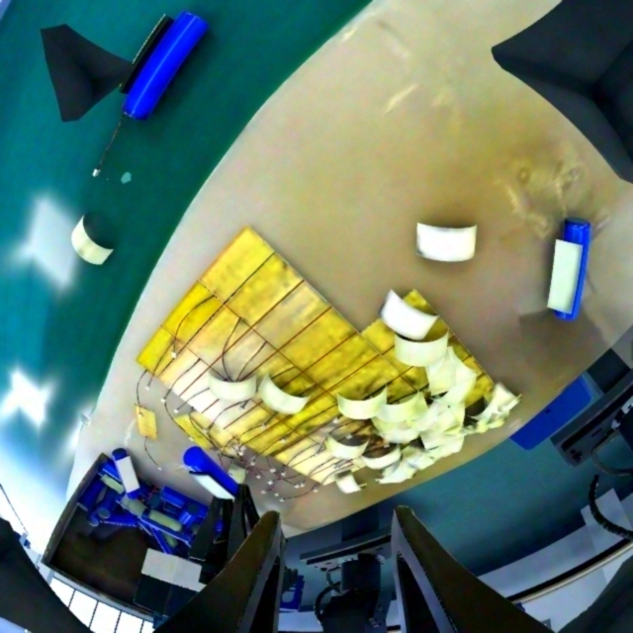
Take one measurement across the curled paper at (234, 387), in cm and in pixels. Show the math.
Actual size ≈ 3.4 cm
Edge pixels: (209, 385), (256, 390)
Size in pixels = √((256 - 209)² + (390 - 385)²) = 47 px
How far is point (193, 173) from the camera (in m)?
0.167
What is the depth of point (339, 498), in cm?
31.6
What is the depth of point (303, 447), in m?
0.264
